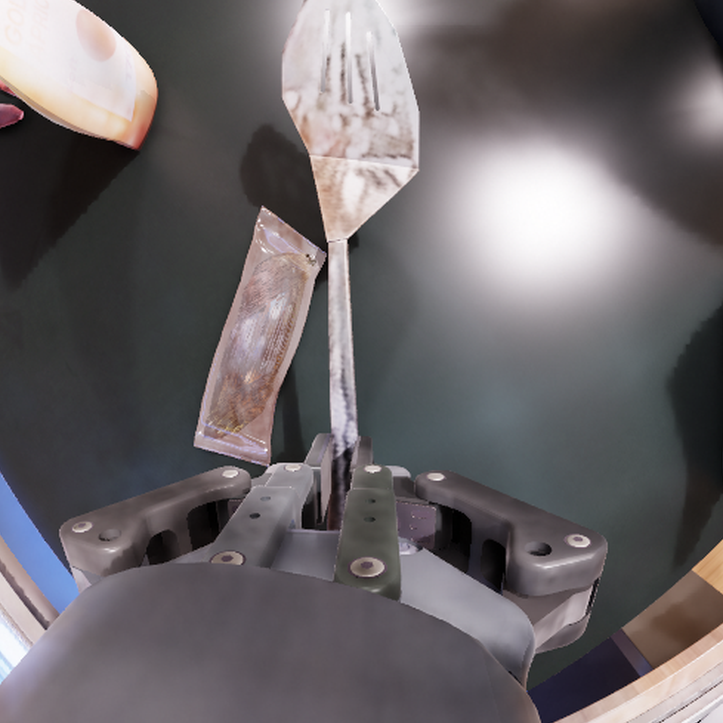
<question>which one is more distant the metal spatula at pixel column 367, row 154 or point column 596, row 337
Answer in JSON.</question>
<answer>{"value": "point column 596, row 337"}</answer>
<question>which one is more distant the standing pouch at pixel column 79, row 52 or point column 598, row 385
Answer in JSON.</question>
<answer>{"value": "point column 598, row 385"}</answer>
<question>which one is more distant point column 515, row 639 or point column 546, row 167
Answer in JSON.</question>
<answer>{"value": "point column 546, row 167"}</answer>
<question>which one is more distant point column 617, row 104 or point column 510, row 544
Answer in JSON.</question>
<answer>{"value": "point column 617, row 104"}</answer>
